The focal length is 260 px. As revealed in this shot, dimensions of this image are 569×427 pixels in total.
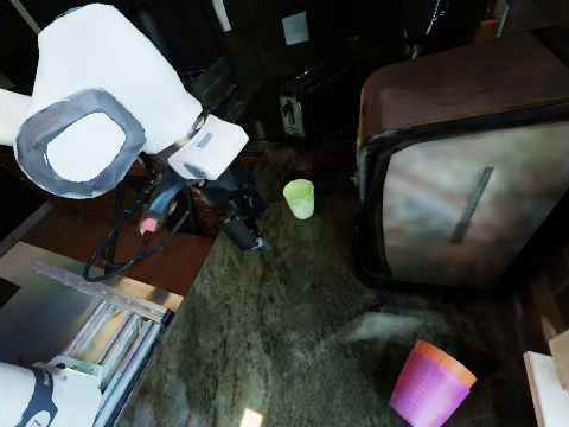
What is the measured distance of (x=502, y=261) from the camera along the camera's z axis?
40.2 centimetres

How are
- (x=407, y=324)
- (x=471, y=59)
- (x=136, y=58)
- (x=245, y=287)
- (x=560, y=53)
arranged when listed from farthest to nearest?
(x=245, y=287)
(x=407, y=324)
(x=471, y=59)
(x=560, y=53)
(x=136, y=58)

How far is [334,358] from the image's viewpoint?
465 mm

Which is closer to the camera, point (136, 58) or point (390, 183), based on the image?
point (136, 58)

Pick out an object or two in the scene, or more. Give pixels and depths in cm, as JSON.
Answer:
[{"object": "toaster", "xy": [332, 93], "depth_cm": 80.8}, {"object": "green cup", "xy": [302, 202], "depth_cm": 63.2}]

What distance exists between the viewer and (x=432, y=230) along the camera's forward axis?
1.250 feet

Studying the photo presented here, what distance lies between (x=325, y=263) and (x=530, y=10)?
633 millimetres

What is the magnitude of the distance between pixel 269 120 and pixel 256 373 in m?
0.94

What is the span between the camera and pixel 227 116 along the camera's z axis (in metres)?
1.23

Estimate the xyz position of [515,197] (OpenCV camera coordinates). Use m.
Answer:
(0.250, -0.018, 0.314)

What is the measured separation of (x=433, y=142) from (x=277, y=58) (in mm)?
1303

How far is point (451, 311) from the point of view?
484 mm

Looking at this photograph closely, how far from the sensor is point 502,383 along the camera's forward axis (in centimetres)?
41.0

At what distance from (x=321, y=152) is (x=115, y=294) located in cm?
76.2

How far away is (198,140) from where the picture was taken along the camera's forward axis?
271 mm

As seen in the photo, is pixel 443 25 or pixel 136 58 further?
pixel 443 25

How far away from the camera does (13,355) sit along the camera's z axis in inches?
25.34

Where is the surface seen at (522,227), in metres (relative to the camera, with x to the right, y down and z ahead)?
(0.283, 0.016, 0.345)
